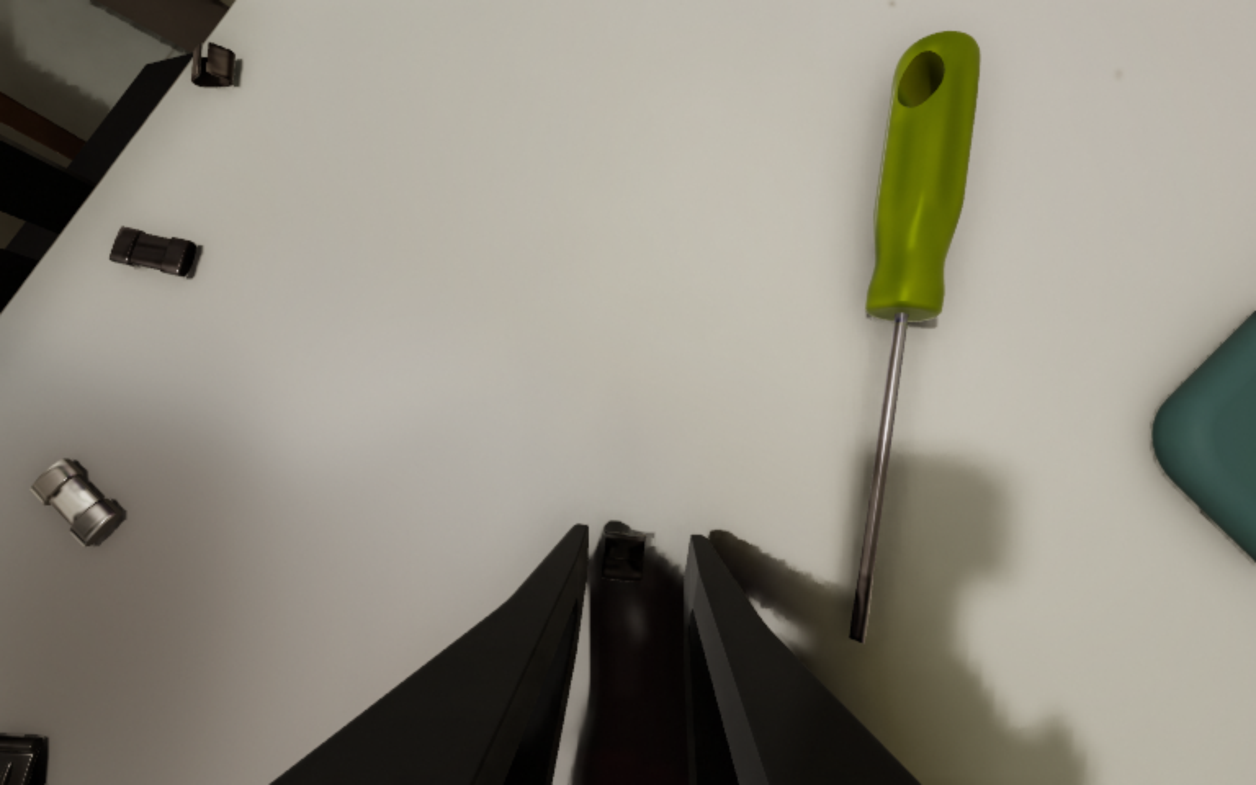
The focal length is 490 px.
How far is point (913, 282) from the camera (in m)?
0.111
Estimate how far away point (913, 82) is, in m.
0.123
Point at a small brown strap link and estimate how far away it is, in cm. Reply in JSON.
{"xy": [221, 64], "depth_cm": 13.4}
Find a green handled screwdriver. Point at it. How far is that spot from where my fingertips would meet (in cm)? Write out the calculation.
Where the fingertips would meet: at (637, 552), depth ≈ 10.9 cm
Green handled screwdriver: at (923, 98), depth ≈ 12.7 cm
Ahead = object depth − fingertip depth = 12.7 − 10.9 = 1.8 cm
Right of the fingertips ≈ 7.4 cm
Down from the fingertips ≈ -11.1 cm
Total distance = √(ahead² + right² + down²) = √(1.8² + 7.4² + (-11.1)²) = 13.5 cm
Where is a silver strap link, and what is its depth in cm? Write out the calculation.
Position in the image: (82, 506)
Edge pixels: (46, 471), (105, 532)
Size in pixels = √((105 − 46)² + (532 − 471)²) = 85 px
True size ≈ 2.1 cm
Distance = focal length × true size ÷ size in pixels = 490 × 2.1 ÷ 85 = 12.1 cm
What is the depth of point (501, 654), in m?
0.061
